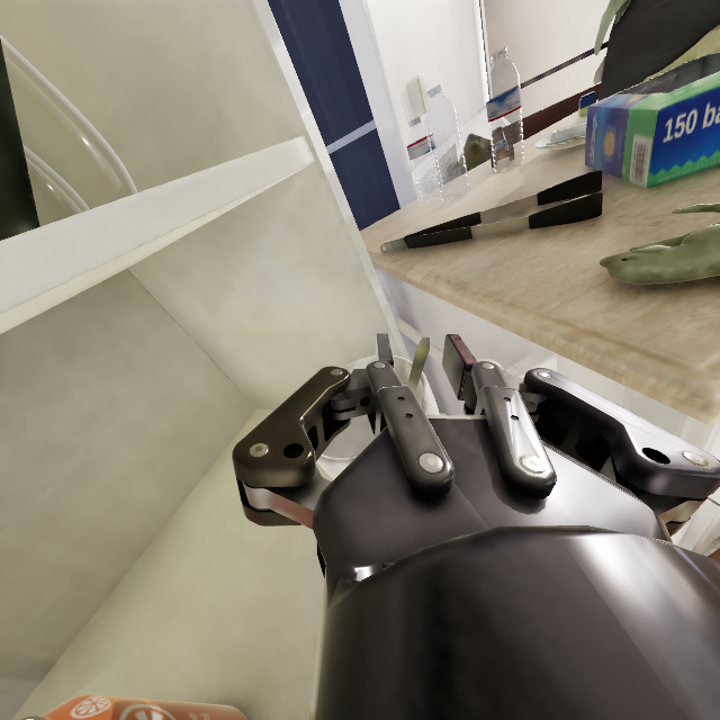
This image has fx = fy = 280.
Measured in 3D, the distance from the green toy reptile at [646, 262] to the clear plastic bottle at [510, 156] is 56.5cm.
The green toy reptile at [646, 262] appears at a camera distance of 20.3cm.
Of point [261, 387] and the clear plastic bottle at [510, 156], the one in front from the camera's view is point [261, 387].
The straight-line distance between point [153, 123] and point [552, 116] is 140.0cm.
Along the optical axis, point [552, 116] is offset behind point [55, 380] by 76.0cm.
From point [55, 380] to point [117, 567] it is 20.4cm.
Of point [117, 567] and point [153, 123], the one nearer the lens is point [153, 123].
